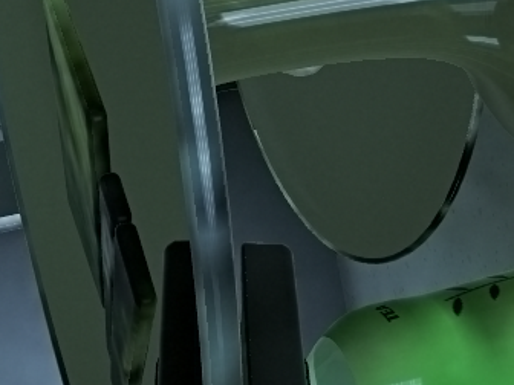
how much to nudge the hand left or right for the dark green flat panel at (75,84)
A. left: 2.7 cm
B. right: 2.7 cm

A

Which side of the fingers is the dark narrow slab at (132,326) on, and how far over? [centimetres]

left: 1.6 cm

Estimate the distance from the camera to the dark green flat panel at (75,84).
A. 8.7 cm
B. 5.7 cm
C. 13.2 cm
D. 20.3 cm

D

